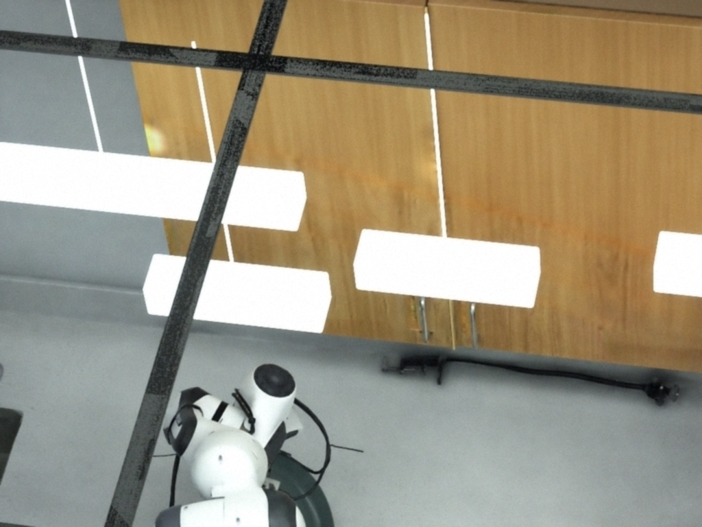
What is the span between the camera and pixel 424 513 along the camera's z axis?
4769 mm

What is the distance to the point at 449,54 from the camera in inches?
151.60

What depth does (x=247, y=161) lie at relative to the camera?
4.109 metres

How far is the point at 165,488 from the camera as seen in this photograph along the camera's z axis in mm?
4845

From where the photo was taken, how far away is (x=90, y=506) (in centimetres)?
483.4

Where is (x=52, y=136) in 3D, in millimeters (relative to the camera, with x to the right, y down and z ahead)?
(-509, -217, 4723)

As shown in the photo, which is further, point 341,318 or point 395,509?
point 395,509

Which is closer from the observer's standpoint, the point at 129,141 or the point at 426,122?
the point at 426,122

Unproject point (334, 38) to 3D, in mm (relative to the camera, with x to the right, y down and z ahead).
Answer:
(-23, -314, 3864)

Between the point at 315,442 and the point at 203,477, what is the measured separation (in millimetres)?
921

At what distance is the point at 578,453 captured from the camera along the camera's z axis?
4.824 metres

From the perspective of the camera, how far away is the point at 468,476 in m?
4.811

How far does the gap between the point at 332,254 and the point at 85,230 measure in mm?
803

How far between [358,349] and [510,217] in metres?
0.955

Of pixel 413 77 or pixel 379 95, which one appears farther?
pixel 379 95

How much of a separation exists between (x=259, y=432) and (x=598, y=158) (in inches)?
28.73

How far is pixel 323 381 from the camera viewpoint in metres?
4.967
